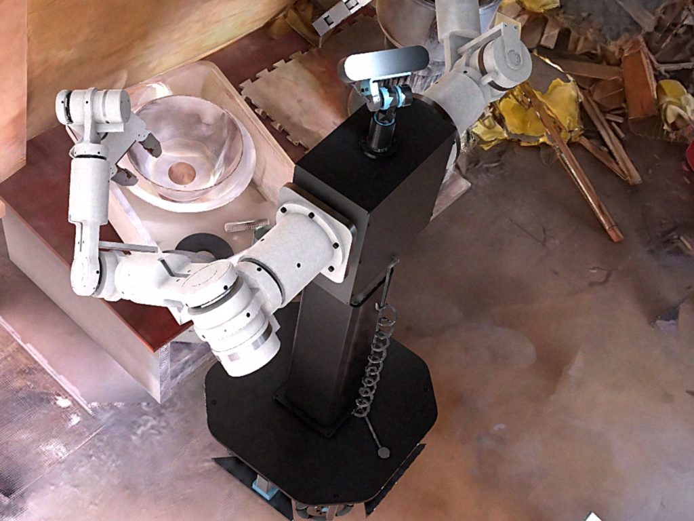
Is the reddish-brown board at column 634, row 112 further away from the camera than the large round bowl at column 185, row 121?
Yes.

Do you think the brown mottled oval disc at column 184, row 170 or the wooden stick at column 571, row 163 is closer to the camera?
The brown mottled oval disc.

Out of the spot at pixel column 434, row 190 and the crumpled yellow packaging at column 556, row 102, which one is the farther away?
The crumpled yellow packaging at column 556, row 102.

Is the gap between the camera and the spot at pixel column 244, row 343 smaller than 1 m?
No.

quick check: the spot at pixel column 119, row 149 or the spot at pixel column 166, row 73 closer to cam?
The spot at pixel column 119, row 149.

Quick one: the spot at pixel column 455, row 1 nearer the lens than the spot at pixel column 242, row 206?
Yes.

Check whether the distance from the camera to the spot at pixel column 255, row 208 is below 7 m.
Yes.

